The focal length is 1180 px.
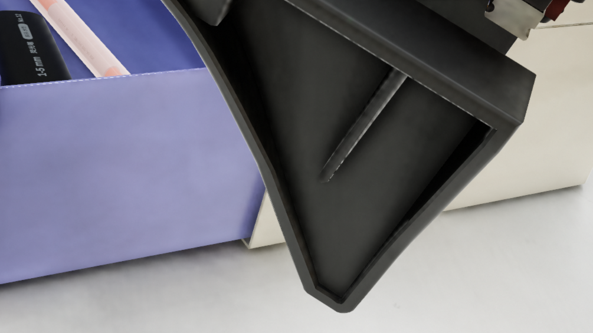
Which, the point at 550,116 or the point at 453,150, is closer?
the point at 453,150

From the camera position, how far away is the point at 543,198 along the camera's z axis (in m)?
0.484

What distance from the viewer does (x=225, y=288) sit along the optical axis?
389mm

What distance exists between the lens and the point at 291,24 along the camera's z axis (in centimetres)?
23.3

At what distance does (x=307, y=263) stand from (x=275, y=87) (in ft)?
0.146

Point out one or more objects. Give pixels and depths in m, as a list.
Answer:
- orange red pen (87, 39): 0.463 m

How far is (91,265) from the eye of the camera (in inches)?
14.78

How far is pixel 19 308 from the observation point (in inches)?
14.06

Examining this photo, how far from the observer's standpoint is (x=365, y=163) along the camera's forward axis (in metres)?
0.246

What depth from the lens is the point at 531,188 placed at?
0.477 m

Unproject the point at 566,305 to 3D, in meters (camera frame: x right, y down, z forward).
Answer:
(0.099, 0.051, 0.429)

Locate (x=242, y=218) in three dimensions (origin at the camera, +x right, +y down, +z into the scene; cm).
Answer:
(-1.8, 1.8, 40.0)

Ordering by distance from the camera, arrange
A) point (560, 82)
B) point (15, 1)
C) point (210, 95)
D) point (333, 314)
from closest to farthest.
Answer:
point (210, 95) < point (333, 314) < point (560, 82) < point (15, 1)

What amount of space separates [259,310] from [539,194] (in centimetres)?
15.6

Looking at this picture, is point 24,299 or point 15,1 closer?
point 24,299

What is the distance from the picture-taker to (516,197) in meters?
0.479

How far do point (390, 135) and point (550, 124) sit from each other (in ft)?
0.753

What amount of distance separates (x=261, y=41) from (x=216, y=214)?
0.161m
